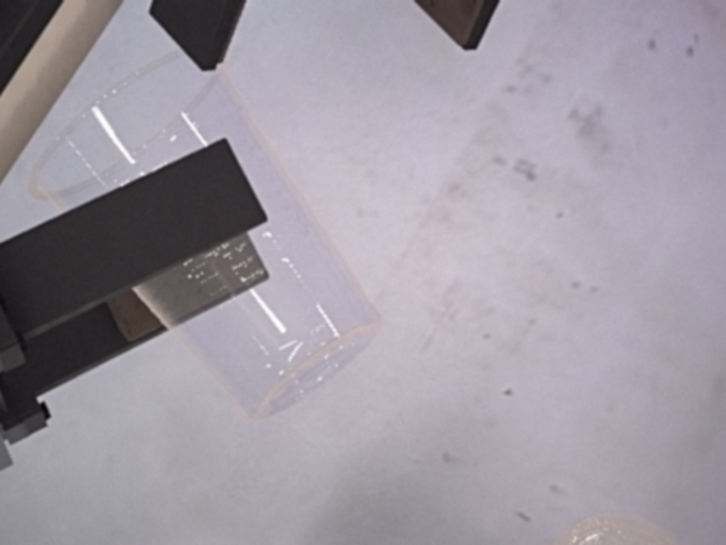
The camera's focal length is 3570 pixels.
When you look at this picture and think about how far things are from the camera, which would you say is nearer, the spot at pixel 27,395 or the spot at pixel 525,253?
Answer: spot at pixel 27,395
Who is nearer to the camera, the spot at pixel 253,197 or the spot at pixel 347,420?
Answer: spot at pixel 253,197
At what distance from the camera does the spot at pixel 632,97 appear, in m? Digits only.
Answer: 1.30
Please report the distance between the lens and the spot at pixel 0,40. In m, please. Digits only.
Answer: 1.82
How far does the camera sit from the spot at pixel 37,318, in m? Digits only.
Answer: 0.97
